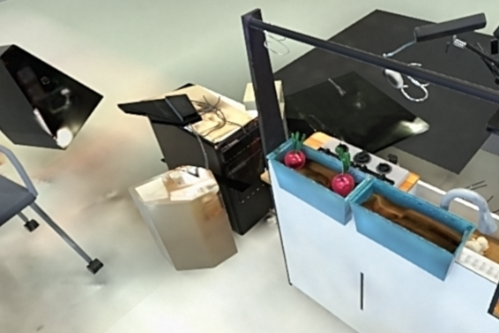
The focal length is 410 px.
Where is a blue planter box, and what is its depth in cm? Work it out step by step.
Position in the image: (435, 252)
Edges: (351, 196), (461, 253)
Size in pixels = √((461 − 351)² + (253 − 196)²) = 124 px
Actual size ≈ 26.7 cm
Distance = focal length × actual size / size in pixels = 410 × 26.7 / 124 = 88.3 cm
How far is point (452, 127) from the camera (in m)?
2.270
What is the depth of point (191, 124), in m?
1.573
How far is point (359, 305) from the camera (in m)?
1.309
